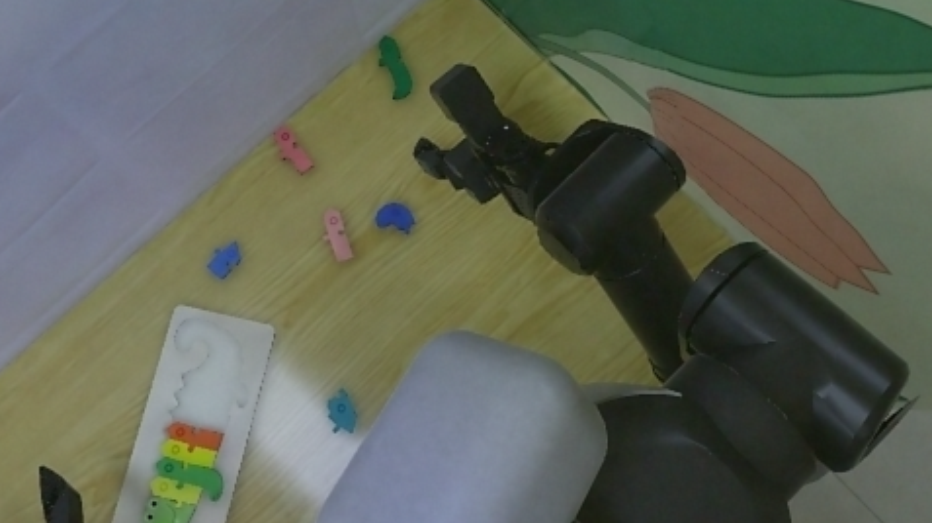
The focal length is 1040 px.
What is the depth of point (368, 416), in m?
1.221
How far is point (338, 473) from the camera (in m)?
1.205
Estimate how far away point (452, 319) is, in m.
1.248
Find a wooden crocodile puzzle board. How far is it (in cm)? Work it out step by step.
Pixel: (223, 346)
Edge pixels: (138, 430), (241, 457)
Span in the image = √((241 − 138)² + (457 − 430)²) = 106 px
Actual span ≈ 12.6 cm
Distance from the camera = focal length × actual span / span in the image = 1040 × 12.6 / 106 = 123.6 cm
